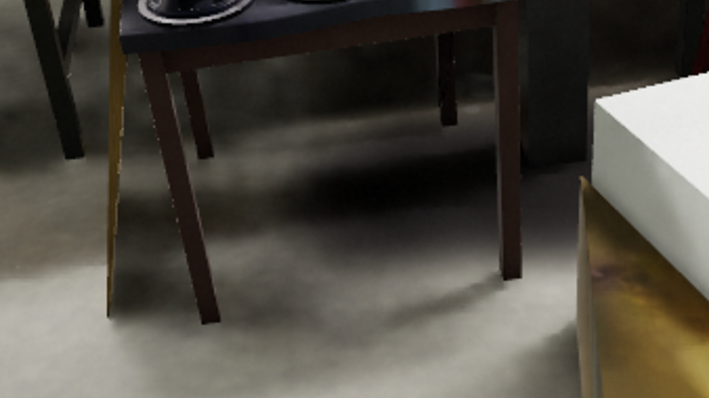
Pixel column 250, row 220 or pixel column 403, row 7, farther from camera?

pixel column 250, row 220

Can you tell how far pixel column 11, row 290 is from the camera (feet)? No need to be exact.

roughly 8 feet

need distance pixel column 701, row 124 to pixel column 11, row 290
Use feet. No need to be exact.

roughly 5 feet

What's the range from the camera to pixel column 38, row 248 (feet)? No need to be exact.

roughly 9 feet

Does pixel column 701, row 124 sit beyond the 3 feet mark from the camera?

yes

